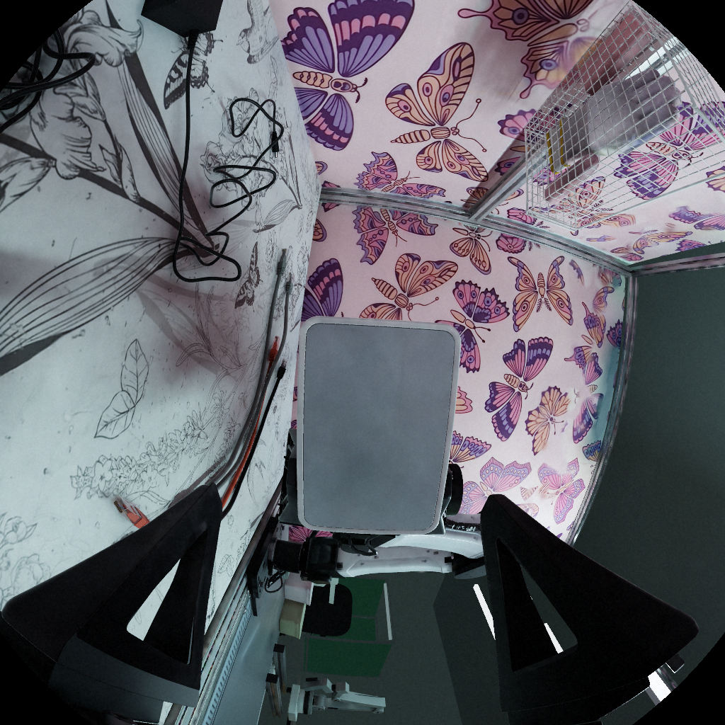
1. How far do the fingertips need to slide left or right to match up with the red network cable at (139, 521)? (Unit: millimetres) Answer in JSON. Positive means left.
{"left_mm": 138}
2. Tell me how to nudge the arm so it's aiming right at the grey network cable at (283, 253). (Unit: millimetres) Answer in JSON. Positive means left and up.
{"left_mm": 112, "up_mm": 36}
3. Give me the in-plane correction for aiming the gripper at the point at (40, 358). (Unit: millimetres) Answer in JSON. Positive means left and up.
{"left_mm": 138, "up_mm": 48}
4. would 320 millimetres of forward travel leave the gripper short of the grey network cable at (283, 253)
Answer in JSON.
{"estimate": true}
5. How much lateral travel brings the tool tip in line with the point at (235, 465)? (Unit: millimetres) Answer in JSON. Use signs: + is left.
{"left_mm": 148}
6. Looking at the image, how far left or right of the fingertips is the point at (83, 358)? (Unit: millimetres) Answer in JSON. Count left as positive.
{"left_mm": 139}
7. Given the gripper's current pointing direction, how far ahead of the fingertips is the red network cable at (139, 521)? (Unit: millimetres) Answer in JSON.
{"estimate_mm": 25}
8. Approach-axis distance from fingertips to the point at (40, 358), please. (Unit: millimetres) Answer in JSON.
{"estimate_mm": 16}
